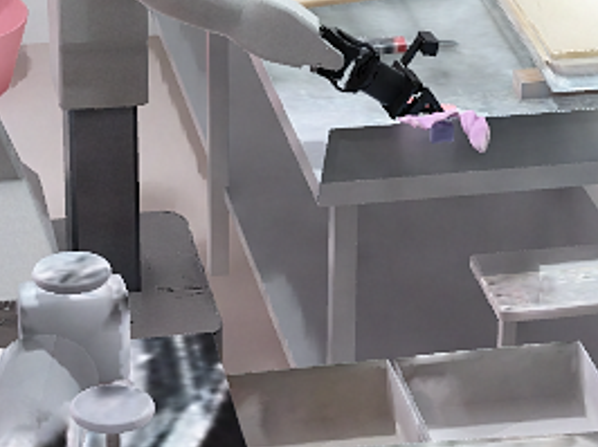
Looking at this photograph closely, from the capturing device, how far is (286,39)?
4.311m

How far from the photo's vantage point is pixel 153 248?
530.1 centimetres

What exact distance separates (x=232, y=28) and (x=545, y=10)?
0.729 metres

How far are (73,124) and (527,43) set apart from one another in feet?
2.718

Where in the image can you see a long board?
(594,79)

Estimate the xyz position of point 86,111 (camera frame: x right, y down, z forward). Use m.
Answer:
(-0.371, -0.197, 4.970)

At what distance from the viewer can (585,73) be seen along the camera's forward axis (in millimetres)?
4615

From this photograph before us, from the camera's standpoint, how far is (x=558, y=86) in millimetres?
4566

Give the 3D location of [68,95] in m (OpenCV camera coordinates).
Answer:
(-0.399, -0.222, 4.926)

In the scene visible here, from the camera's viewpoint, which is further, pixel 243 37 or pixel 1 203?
pixel 1 203

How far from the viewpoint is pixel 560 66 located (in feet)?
15.215

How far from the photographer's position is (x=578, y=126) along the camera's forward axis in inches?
172.28

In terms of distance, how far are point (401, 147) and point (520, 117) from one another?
0.190 metres

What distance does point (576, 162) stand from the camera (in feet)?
14.450

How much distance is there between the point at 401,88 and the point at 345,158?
0.160 meters

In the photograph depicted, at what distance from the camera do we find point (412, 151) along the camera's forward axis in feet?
14.231

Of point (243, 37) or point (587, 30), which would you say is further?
point (587, 30)
